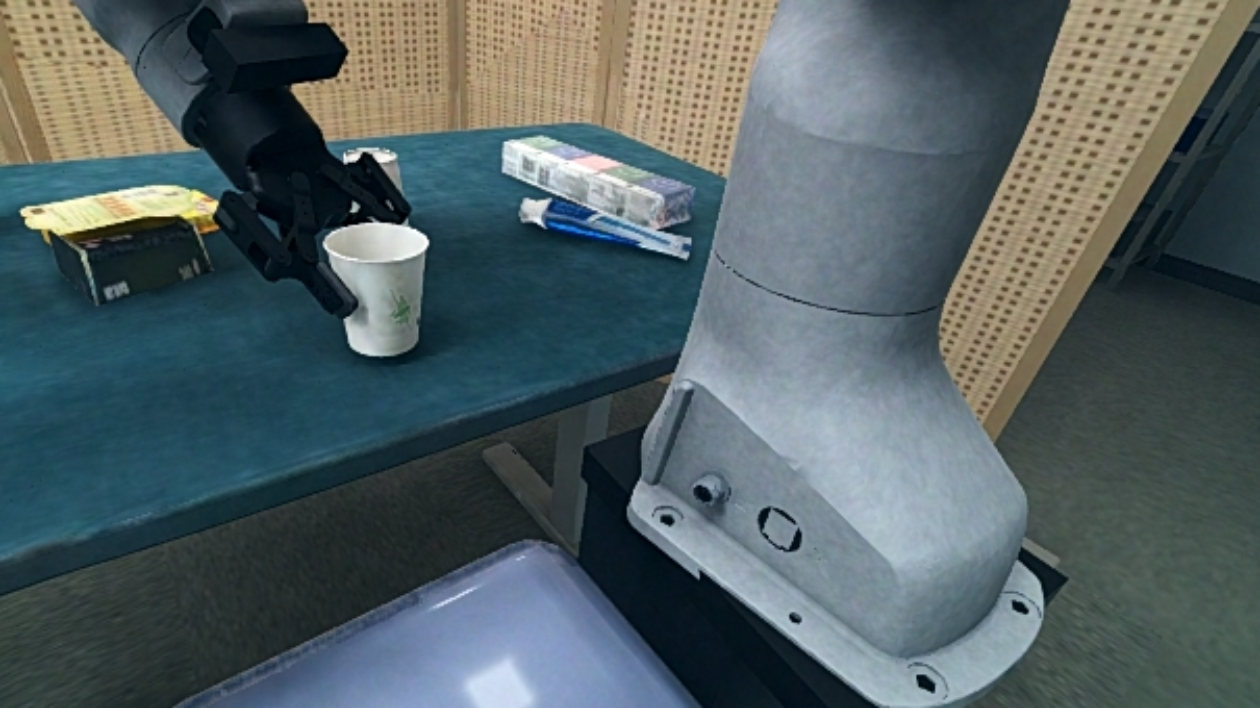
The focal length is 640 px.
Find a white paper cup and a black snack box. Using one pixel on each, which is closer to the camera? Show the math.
White paper cup: pixel (396, 294), depth ≈ 44.9 cm
Black snack box: pixel (175, 250), depth ≈ 55.9 cm
Depths: 44.9 < 55.9
Closer: white paper cup
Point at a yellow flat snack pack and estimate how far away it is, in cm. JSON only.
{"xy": [155, 207], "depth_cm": 55.2}
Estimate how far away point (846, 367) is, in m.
0.28
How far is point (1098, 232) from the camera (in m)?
1.04
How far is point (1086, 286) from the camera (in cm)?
107.8
